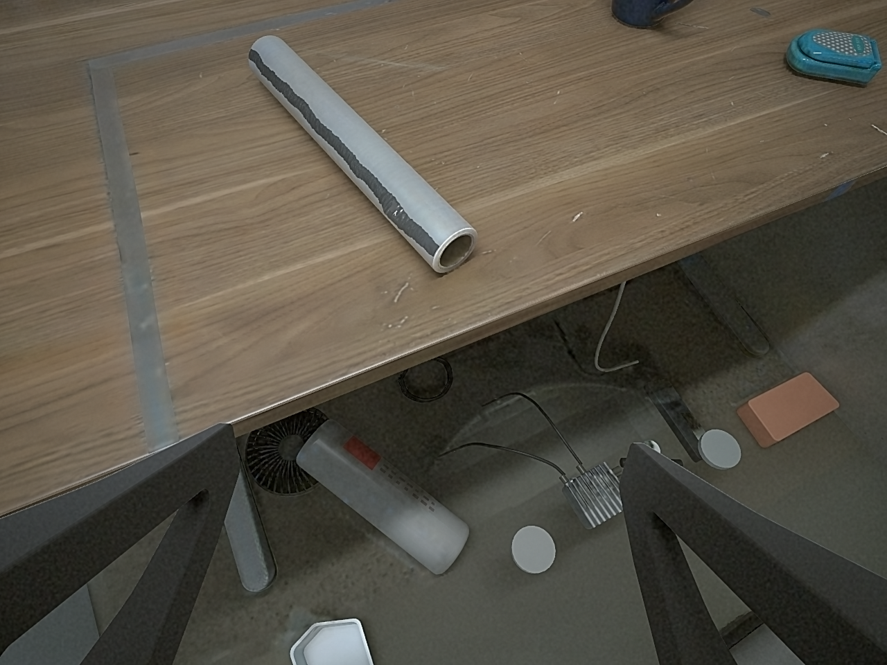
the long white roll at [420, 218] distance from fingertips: 0.297 meters
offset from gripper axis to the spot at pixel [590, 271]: right: 0.121 meters, down: 0.074 meters
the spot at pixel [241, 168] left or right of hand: left
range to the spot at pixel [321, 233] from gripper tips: 0.352 meters
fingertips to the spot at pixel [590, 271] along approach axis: 0.308 meters
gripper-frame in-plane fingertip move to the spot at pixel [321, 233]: left: 0.109 meters, down: 0.049 meters
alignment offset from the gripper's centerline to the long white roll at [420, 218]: left: 0.020 meters, down: 0.026 meters
